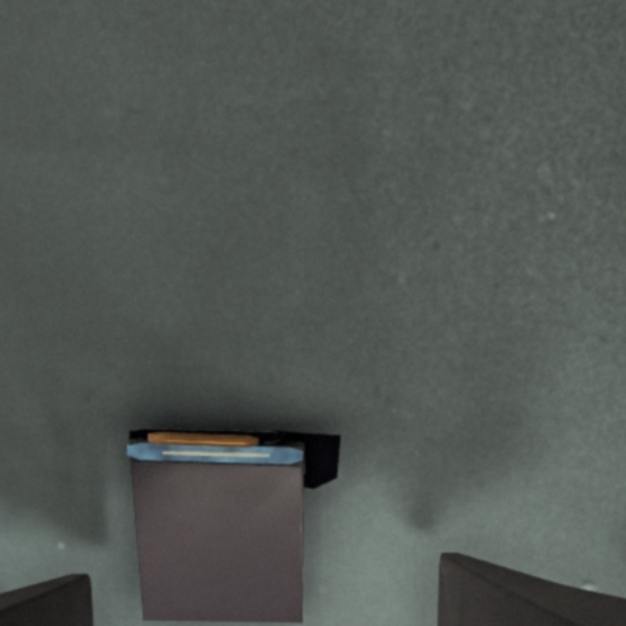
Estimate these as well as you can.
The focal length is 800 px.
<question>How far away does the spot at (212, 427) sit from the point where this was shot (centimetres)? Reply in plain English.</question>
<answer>It's roughly 12.7 centimetres from the lens.</answer>
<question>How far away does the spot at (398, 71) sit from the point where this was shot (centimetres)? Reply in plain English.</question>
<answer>It's roughly 11.7 centimetres from the lens.</answer>
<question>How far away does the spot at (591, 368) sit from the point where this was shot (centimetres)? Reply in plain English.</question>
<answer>It's roughly 12.5 centimetres from the lens.</answer>
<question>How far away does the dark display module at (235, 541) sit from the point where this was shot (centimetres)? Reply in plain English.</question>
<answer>It's roughly 12.6 centimetres from the lens.</answer>
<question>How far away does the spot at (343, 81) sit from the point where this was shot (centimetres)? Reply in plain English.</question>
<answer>It's roughly 11.7 centimetres from the lens.</answer>
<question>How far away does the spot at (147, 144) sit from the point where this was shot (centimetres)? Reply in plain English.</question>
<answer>It's roughly 11.9 centimetres from the lens.</answer>
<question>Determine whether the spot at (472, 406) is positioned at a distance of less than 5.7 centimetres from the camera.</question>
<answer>No</answer>
